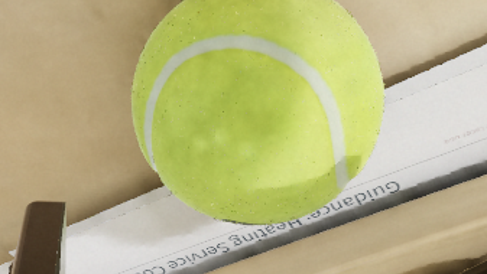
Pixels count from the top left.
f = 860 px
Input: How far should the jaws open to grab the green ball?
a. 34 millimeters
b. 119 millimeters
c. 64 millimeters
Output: c
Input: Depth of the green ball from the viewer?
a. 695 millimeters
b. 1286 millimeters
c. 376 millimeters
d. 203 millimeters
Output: d
